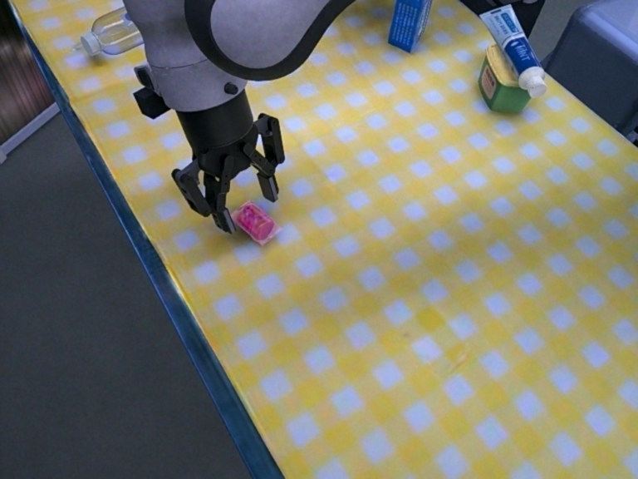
**Question:** camera distance: the pink wrapped candy at (252, 224) less than the toothpaste tube at (514, 51)? Format: JSON
**Answer:** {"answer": true}

**Question:** distance from camera to point (403, 181) (millimeters)? Format: JSON
**Answer:** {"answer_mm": 758}

**Question:** Where along the depth axis is point (601, 90), counting from the camera (millimeters)? Format: JSON
**Answer:** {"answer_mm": 1001}

**Question:** What's the straight distance from the pink wrapped candy at (252, 224) over to the toothpaste tube at (514, 51) (millimeters)? Format: JSON
**Answer:** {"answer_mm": 455}

**Question:** Work out whether point (286, 89) or point (152, 238) is the more distant one. Format: JSON
**Answer:** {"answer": "point (286, 89)"}

**Question:** Tell me if point (12, 102) is nearer to the camera than 3000 mm. Format: JSON
**Answer:** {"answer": true}

